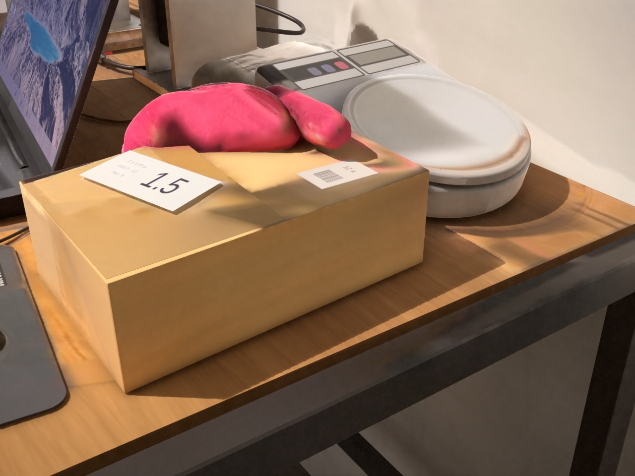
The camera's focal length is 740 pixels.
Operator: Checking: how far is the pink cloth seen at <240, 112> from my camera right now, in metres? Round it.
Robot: 0.47
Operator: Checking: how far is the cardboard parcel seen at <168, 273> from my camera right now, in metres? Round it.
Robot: 0.36
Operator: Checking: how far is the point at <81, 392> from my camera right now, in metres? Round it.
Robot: 0.37
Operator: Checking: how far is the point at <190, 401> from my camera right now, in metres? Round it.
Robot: 0.37
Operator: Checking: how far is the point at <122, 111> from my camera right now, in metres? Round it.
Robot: 0.74
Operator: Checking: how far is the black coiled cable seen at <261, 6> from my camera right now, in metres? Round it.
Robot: 0.90
